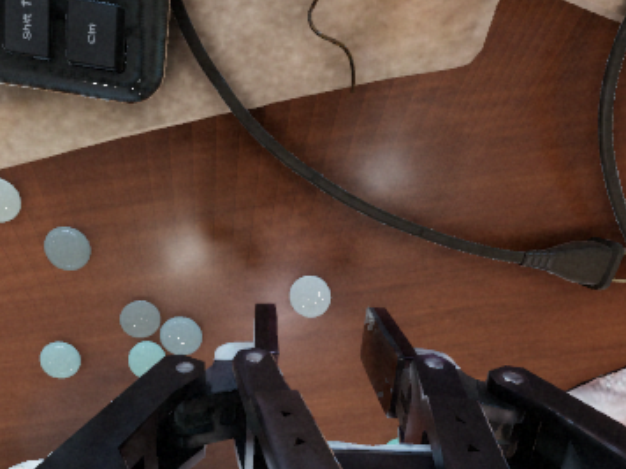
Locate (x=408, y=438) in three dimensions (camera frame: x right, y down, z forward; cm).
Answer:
(2.3, 5.2, 11.6)

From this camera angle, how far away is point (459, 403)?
0.102 m

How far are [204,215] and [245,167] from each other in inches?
1.07

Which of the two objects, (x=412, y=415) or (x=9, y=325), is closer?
(x=412, y=415)

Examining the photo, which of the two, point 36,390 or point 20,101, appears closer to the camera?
point 20,101

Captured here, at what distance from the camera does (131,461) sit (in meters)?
0.083

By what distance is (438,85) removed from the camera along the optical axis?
0.656ft

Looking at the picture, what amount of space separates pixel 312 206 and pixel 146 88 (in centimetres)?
8.3

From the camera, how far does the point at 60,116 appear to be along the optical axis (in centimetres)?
17.1

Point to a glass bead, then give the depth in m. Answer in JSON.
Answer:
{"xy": [310, 288], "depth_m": 0.205}

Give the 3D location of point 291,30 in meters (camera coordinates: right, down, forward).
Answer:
(-0.010, -0.075, 0.177)

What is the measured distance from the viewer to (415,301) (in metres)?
0.221

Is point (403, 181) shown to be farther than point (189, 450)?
Yes

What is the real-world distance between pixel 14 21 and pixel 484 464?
176 mm

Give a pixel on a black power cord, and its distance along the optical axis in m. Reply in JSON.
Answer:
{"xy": [596, 266], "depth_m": 0.210}

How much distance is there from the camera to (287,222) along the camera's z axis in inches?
8.01

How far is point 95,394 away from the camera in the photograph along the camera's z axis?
0.209 m

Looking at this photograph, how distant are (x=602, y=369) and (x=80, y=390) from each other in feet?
0.855

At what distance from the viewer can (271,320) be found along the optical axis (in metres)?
0.147
